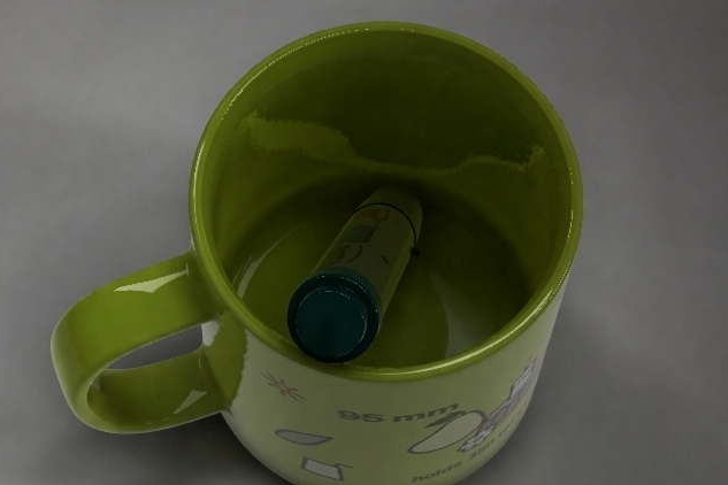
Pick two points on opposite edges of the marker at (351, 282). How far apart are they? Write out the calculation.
Real span ≈ 1.8 cm
Opposite edges: (316, 265), (389, 301)
Apparent span = √((389 − 316)² + (301 − 265)²) = 81 px
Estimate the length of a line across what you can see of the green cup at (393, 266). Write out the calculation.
Real span ≈ 8.3 cm
Opposite edges: (188, 204), (556, 316)
Apparent span = √((556 − 188)² + (316 − 204)²) = 385 px
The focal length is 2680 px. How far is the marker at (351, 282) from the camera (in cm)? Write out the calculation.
Depth = focal length × real span / apparent span = 2680 × 1.8 / 81 = 59.6 cm
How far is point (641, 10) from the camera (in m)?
0.701
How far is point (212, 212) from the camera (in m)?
0.609
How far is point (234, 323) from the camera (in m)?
0.580
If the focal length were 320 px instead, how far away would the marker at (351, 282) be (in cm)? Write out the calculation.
Depth = focal length × real span / apparent span = 320 × 1.8 / 81 = 7.1 cm
